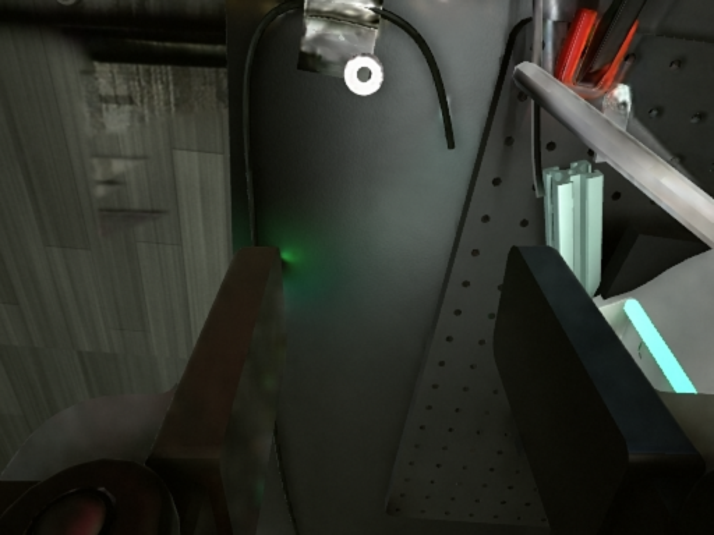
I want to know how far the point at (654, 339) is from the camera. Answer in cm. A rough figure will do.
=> About 26cm
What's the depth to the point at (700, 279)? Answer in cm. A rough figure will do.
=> About 27cm
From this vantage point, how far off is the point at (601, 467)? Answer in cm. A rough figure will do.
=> About 4cm
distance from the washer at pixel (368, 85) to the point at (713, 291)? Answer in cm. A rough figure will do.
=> About 22cm
